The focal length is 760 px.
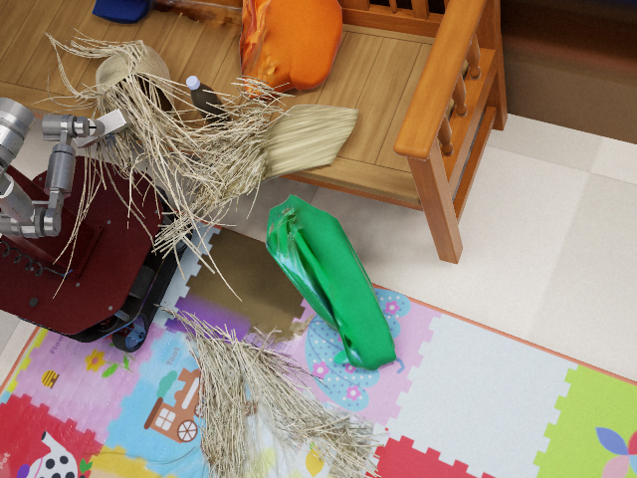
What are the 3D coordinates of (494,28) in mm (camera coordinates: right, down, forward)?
(457, -548, 1969)

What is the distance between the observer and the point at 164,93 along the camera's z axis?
2.06m

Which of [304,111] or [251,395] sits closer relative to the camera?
[304,111]

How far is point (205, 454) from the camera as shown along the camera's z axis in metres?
2.23

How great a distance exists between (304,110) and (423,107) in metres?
0.49

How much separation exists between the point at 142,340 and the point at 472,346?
3.391 ft

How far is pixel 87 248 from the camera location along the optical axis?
88.24 inches

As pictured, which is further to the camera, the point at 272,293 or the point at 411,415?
the point at 272,293

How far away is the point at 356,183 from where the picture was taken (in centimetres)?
199.4

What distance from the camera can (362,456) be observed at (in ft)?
6.92

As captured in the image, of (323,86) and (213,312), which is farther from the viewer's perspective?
(213,312)

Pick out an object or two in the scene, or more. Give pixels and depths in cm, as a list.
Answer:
- green bag (311, 267): 211.8 cm

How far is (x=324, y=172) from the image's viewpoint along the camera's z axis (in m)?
2.03

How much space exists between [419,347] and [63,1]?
1652 mm

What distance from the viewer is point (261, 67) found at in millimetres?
2085

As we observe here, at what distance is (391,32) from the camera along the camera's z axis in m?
2.15

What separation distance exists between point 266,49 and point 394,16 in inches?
14.56

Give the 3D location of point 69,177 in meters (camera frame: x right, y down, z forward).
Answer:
(-0.577, -0.142, 1.752)
